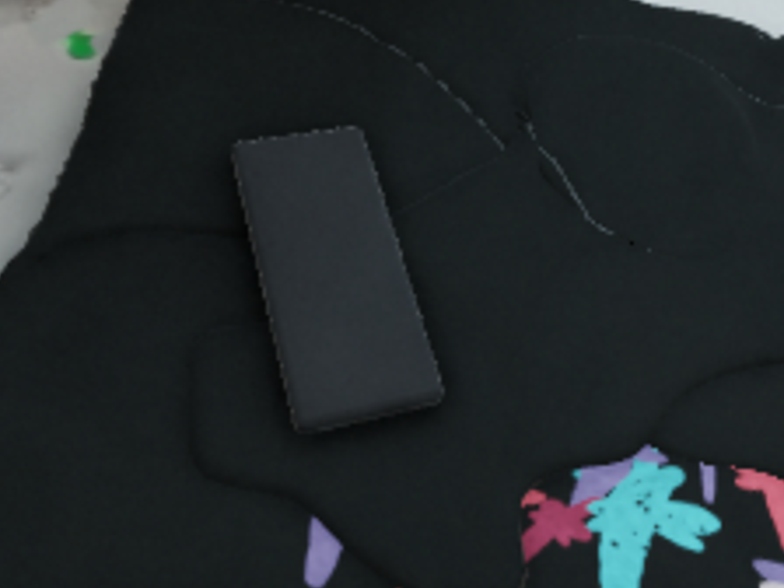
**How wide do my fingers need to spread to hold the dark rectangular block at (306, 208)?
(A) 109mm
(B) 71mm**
B

